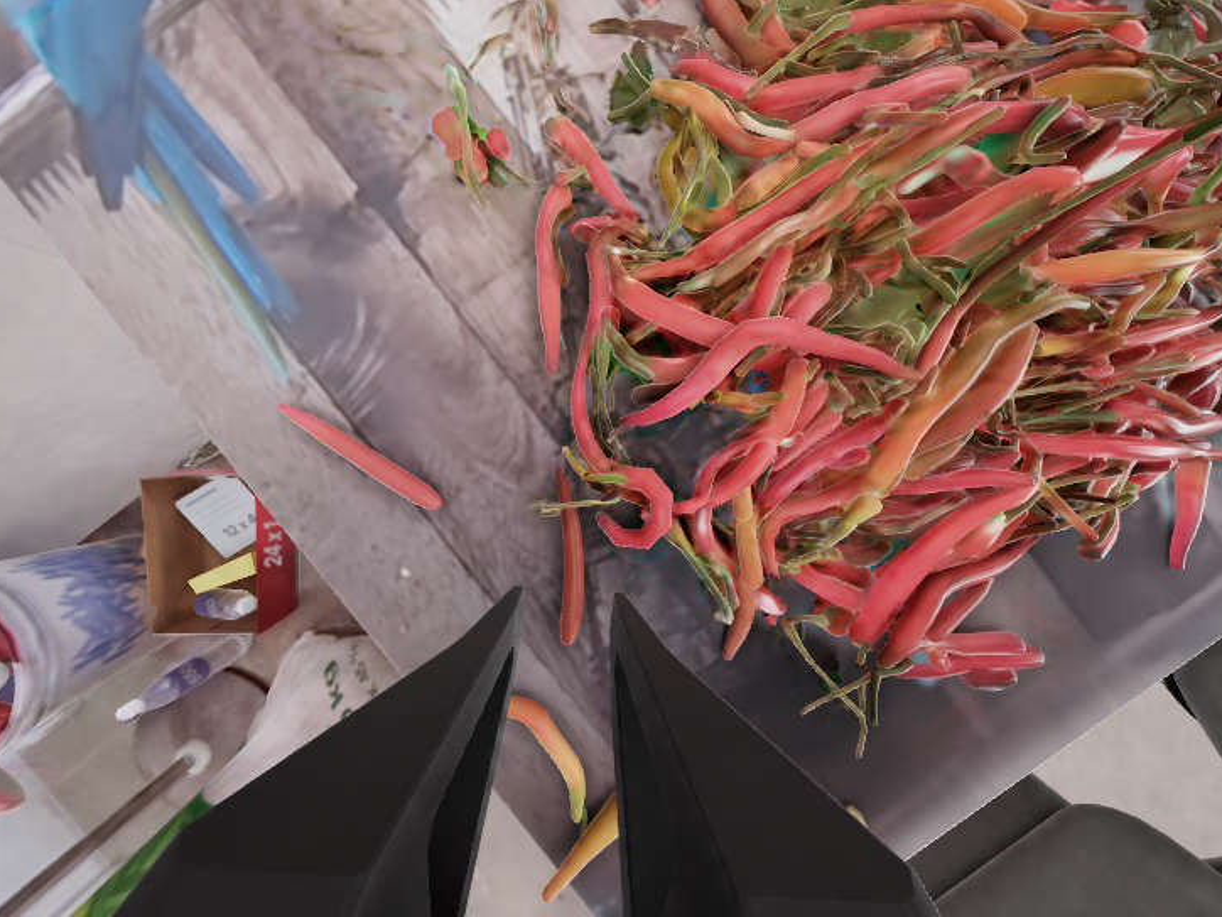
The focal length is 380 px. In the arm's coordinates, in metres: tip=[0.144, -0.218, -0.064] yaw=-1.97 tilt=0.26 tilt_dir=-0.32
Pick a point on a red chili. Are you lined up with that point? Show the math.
Red chili: at (571, 539)
Going straight down, the gripper lands at: (573, 560)
Gap right in the image ≈ -0.001 m
Gap up in the image ≈ 0.008 m
Image right, in the arm's axes = (cos(yaw), sin(yaw)) = (cos(-1.97), sin(-1.97)) = (-0.389, -0.921)
Image up, in the arm's axes = (-sin(yaw), cos(yaw)) = (0.921, -0.389)
Move = gap right · image right + gap up · image up = -0.001 · (-0.389, -0.921) + 0.008 · (0.921, -0.389) = (0.008, -0.002) m
Goal = tip + move = (0.144, -0.218) + (0.008, -0.002) = (0.152, -0.220) m
Length of the move = √(0.008² + (-0.002)²) = 0.008 m
Lined up (within 0.02 m)? 0.008 < 0.02, so yes
